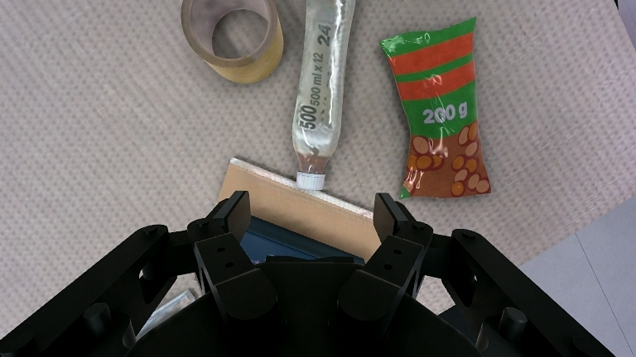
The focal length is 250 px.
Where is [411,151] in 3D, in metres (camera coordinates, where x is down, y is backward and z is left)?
(-0.031, -0.287, -0.108)

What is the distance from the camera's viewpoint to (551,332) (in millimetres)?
60

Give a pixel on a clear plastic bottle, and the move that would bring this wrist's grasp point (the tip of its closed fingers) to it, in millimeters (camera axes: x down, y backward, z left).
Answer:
[316,75], offset (-117, -90, -2)

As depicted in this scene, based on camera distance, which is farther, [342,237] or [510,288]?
[342,237]

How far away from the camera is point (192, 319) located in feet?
0.207

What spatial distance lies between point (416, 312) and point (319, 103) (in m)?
0.212

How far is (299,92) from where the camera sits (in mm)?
252

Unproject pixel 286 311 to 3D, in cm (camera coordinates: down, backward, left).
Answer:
(3.5, -6.6, 0.8)

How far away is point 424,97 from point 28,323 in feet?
0.980

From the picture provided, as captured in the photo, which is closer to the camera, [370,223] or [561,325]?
[561,325]

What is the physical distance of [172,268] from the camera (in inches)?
4.00

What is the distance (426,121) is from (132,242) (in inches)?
10.61

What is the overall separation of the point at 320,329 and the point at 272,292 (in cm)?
1.5

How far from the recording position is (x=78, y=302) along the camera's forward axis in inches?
2.61

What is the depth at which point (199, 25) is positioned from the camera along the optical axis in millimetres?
250

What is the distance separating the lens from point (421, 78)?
26.4 cm

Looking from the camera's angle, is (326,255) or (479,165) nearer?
(326,255)

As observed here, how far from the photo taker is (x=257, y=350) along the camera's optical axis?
0.056 meters
